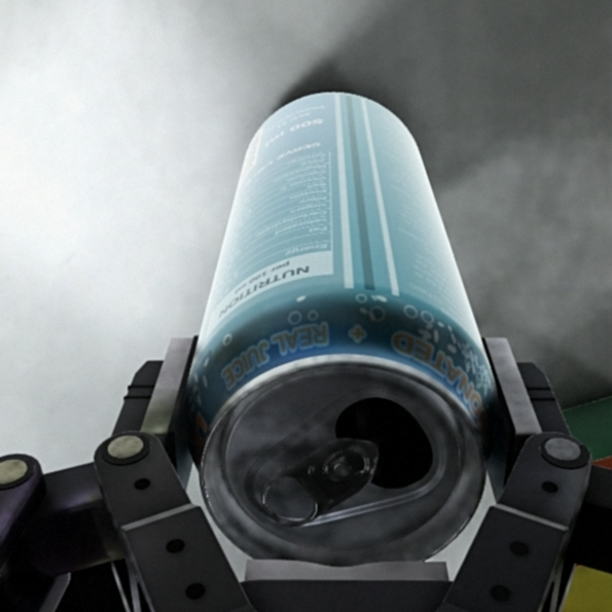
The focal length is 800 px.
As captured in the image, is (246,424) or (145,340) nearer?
(246,424)

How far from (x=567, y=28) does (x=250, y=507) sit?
8.15 inches

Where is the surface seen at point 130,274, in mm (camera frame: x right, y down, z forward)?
(-72, -13, 329)

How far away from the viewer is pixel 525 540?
0.386 ft

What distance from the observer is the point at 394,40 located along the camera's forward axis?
280 mm

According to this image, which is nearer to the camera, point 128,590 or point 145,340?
point 128,590

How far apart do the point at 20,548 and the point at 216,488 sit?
0.037 m

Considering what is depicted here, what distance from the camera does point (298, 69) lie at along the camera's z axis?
286 mm

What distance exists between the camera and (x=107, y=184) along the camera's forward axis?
310mm

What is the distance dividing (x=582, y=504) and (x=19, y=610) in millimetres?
99

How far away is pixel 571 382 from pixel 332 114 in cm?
17.6

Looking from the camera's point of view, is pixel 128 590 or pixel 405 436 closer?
pixel 128 590

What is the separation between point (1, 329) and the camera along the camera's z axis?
34.4 centimetres

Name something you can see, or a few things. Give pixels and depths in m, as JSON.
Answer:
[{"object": "blue can", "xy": [352, 316], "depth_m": 0.146}]

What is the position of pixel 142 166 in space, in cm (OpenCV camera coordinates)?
(-6.2, -5.3, 30.6)

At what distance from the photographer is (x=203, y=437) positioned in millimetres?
154

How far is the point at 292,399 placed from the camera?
0.147 metres

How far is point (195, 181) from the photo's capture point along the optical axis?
0.308 m
